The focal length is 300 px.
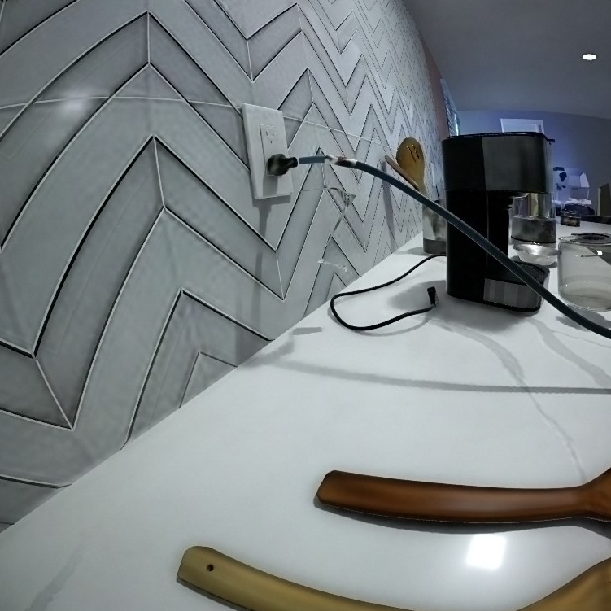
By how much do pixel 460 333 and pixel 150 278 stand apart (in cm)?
34.9

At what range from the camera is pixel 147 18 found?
171 millimetres

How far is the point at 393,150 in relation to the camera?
0.78 metres

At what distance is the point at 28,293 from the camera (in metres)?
0.15

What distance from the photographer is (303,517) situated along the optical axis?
0.512 ft

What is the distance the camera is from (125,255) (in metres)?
0.22

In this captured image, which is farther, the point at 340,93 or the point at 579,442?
the point at 340,93

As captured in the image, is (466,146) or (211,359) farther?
(466,146)

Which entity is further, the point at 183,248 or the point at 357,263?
the point at 357,263

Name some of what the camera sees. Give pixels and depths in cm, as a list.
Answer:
- dark wooden ladle [431, 508]: 13.5 cm
- socket [266, 138]: 33.2 cm
- slotted wooden spoon [403, 152]: 64.3 cm

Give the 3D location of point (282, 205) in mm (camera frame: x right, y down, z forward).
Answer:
(-30, -132, 387)

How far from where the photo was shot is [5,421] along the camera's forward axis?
0.13 metres

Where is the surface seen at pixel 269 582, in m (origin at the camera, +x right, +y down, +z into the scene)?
(-0.018, 0.143, 0.110)

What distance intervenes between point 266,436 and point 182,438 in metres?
0.08

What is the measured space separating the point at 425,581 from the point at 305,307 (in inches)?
15.17

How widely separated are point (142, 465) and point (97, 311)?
131mm

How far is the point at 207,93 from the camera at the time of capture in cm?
25.6

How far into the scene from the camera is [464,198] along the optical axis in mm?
379
